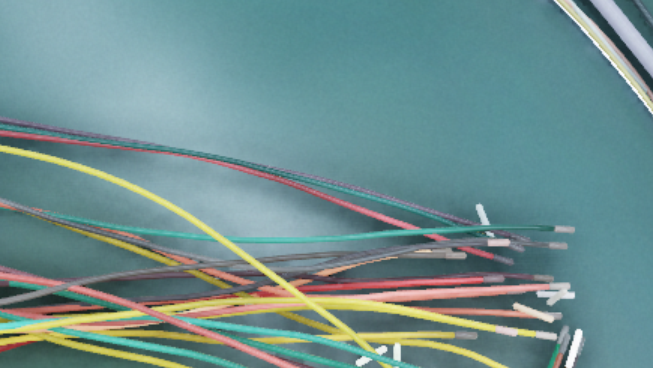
What's the distance from my viewpoint to the spot at 547,263? Answer in a sentence. -> It's 0.258 m away.
which one is more distant the spot at 532,12 or the spot at 514,289
Answer in a sentence. -> The spot at 532,12 lies farther out.
Camera-to-spot at 400,65 range? Answer in a sentence. -> The spot at 400,65 sits about 0.274 m away.
Find the depth of the spot at 632,298. Tell me briefly. -> Somewhere near 0.258 m.
In three-dimensional space, how far apart are the spot at 394,12 and the spot at 514,289? Tell me briefly. -> Somewhere around 0.088 m.
What's the z-distance of the spot at 394,12 from the camera? Answer in a sentence. -> It's roughly 0.280 m from the lens.
Find the depth of the spot at 602,332. Tell me briefly. -> Around 0.253 m.
